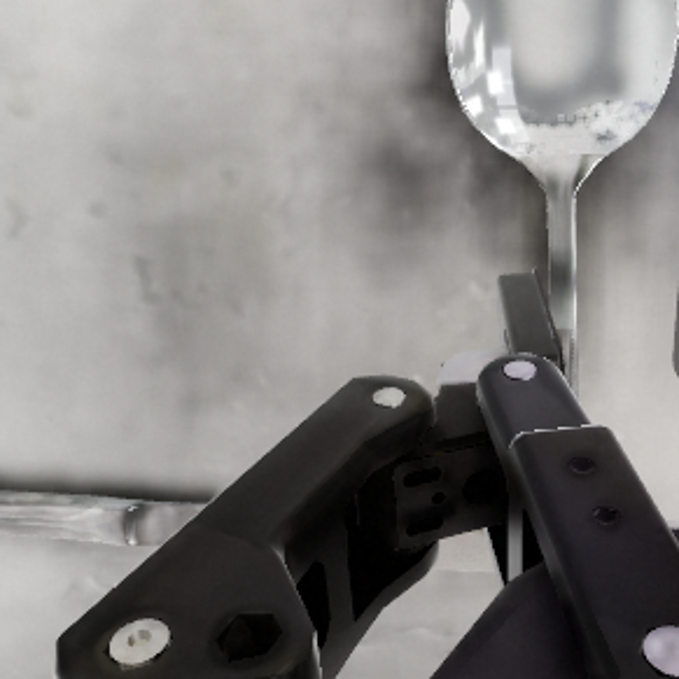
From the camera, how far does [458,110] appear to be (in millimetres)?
178

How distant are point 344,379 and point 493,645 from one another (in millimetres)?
126

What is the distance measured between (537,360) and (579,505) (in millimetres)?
39

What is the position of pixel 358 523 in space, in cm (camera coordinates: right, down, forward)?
(0.3, 2.6, 13.0)

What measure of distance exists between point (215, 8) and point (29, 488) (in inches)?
4.86

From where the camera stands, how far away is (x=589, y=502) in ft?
0.293

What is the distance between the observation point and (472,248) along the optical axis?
0.625 ft

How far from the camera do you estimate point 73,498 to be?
226mm

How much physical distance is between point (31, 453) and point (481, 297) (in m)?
0.113

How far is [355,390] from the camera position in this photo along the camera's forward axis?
0.405 feet

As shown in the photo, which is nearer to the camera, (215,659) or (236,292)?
(215,659)

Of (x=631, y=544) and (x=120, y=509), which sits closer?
(x=631, y=544)

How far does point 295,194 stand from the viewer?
19.1 centimetres

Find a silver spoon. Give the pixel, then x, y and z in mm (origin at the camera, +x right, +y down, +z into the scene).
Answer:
(570, 64), at (44, -53, 168)

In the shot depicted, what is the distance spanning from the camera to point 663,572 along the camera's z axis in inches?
3.12

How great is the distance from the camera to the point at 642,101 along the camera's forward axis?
166 mm

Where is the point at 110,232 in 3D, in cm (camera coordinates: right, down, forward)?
(-4.8, -2.3, 20.0)
